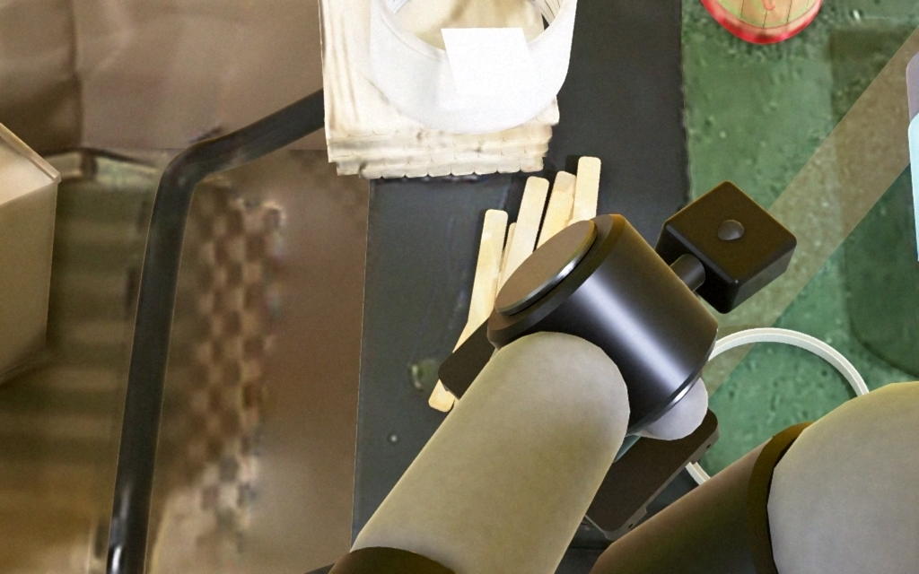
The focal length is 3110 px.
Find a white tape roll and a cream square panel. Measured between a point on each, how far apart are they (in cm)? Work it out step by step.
White tape roll: at (448, 82), depth ≈ 147.7 cm
Cream square panel: at (370, 151), depth ≈ 152.1 cm
Offset across the image ≈ 4.9 cm
Depth offset = 152.1 - 147.7 = 4.4 cm
Distance = sqrt(offset across the image^2 + depth offset^2) = sqrt(4.9^2 + 4.4^2) = 6.6 cm
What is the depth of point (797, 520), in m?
0.670
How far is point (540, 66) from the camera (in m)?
1.483
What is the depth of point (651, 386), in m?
1.067
